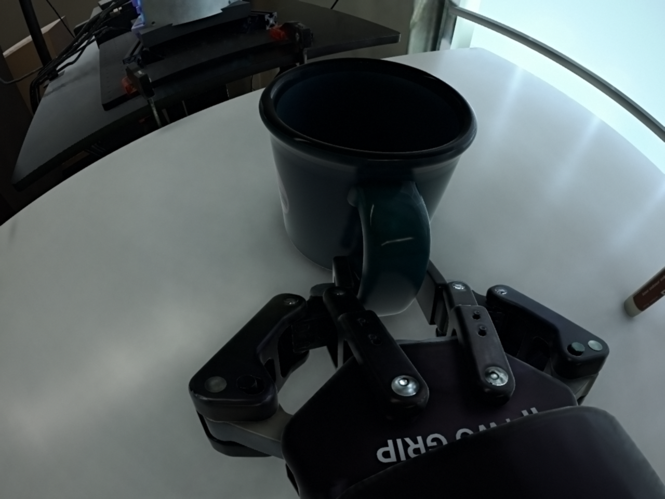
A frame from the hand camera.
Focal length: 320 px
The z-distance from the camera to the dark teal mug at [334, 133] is 8.0 in.
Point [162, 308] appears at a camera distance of 6.8 in.
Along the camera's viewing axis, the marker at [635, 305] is 6.3 in out.
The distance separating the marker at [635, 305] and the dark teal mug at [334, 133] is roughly 10.4 in.
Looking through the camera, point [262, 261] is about 7.6 in away.
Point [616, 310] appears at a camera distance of 6.8 in.
